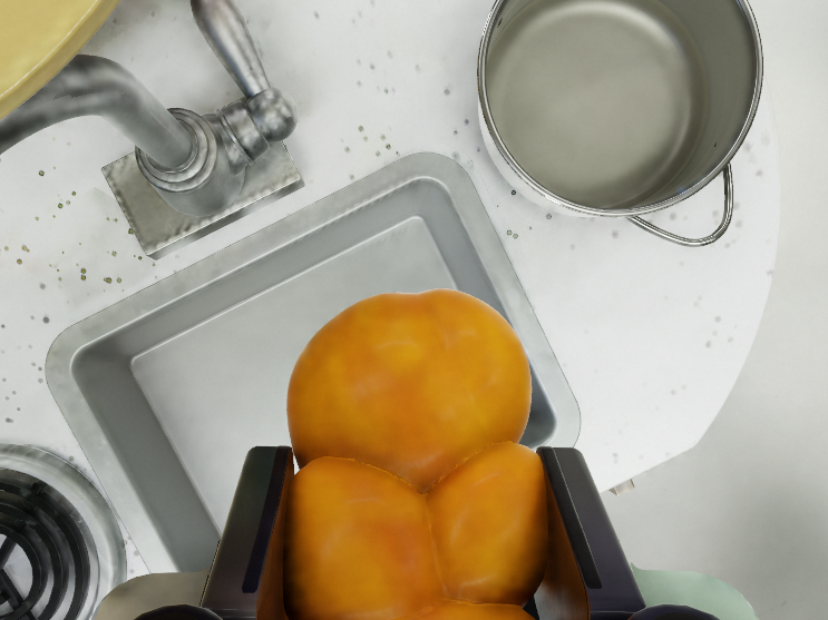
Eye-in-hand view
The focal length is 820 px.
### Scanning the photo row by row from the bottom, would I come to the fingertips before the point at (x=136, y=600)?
no

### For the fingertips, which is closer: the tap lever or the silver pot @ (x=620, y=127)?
the tap lever

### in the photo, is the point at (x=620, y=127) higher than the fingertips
yes

